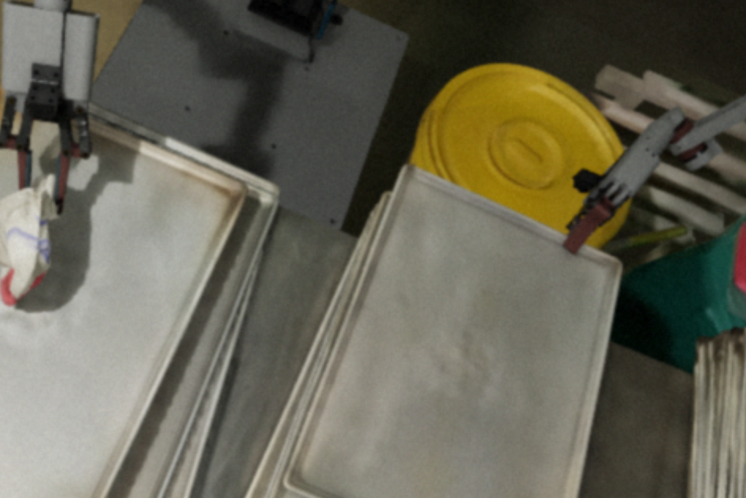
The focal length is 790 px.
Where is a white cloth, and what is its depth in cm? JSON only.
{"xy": [22, 247], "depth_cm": 74.8}
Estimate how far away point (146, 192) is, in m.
0.920
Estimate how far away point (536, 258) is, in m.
1.053
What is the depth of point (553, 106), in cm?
155.1
